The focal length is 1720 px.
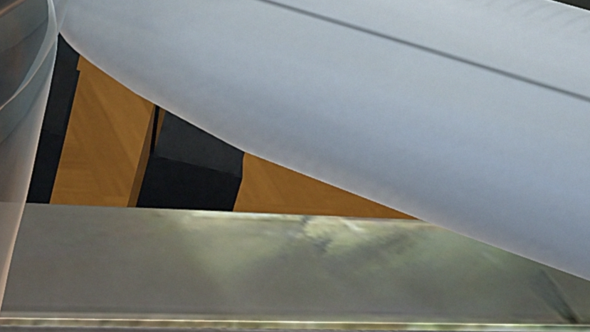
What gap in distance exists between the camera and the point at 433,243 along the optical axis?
2.367 ft

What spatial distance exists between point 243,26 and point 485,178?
6.0cm

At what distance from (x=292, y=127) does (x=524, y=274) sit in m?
0.408

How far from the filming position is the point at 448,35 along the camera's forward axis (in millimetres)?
303

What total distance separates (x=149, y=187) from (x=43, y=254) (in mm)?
268

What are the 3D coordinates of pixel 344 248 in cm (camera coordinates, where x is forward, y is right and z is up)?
(69.8, 2.0, -3.3)

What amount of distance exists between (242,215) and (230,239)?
21mm

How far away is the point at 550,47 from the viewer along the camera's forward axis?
0.293 metres

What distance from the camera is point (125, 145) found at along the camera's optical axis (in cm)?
216.1

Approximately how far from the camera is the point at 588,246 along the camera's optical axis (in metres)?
0.289

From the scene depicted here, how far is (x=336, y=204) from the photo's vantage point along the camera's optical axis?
2176 millimetres

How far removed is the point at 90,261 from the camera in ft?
2.092

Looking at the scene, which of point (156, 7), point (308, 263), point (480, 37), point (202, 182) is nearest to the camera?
point (480, 37)

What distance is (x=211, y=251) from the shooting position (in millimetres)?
668

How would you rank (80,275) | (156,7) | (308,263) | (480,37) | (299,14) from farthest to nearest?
(308,263) → (80,275) → (156,7) → (299,14) → (480,37)

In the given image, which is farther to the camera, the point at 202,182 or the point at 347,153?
the point at 202,182

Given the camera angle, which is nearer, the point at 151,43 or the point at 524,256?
the point at 524,256

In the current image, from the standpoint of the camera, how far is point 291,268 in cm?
67.2

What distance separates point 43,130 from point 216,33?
56.5 centimetres

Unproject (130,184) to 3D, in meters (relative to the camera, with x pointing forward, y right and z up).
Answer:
(2.079, -0.198, -0.023)

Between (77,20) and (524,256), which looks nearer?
(524,256)

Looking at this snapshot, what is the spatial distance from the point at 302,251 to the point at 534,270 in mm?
106

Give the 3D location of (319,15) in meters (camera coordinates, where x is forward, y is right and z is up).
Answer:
(0.318, 0.004, 0.028)
